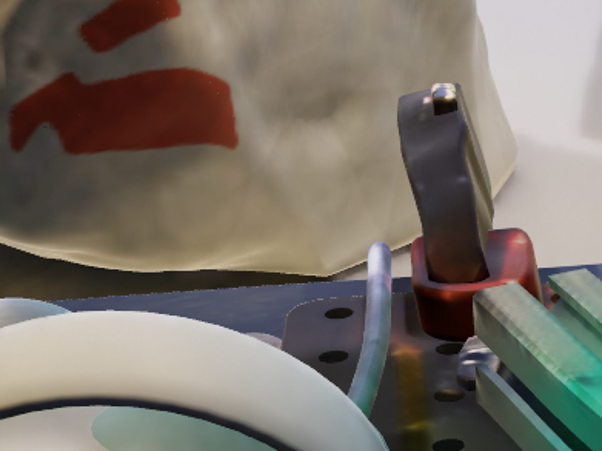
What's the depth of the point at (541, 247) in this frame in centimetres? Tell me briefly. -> Close to 94.4 centimeters.
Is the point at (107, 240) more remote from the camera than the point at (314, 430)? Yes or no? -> yes
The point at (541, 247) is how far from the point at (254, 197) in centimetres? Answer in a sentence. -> My estimate is 10.5 centimeters.
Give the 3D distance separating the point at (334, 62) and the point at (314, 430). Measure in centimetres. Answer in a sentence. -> They're about 47.2 centimeters apart.
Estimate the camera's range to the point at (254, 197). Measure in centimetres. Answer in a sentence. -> I'd say 90.0 centimeters.
